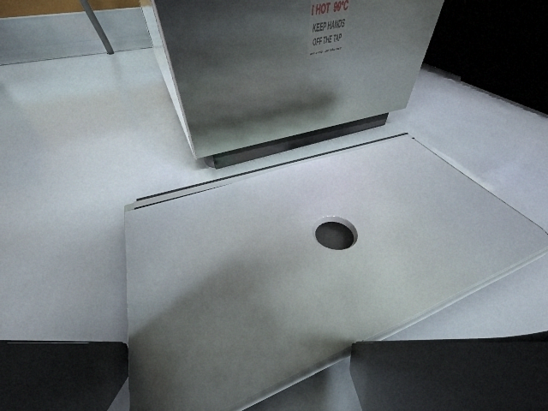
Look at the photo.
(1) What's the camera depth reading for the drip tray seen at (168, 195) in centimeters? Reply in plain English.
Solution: The z-distance from the camera to the drip tray seen at (168, 195) is 13.4 centimeters.
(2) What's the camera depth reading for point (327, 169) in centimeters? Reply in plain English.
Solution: The z-distance from the camera to point (327, 169) is 14.8 centimeters.
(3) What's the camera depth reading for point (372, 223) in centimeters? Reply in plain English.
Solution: The z-distance from the camera to point (372, 223) is 12.1 centimeters.
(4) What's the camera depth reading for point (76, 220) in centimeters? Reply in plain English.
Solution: The z-distance from the camera to point (76, 220) is 15.4 centimeters.
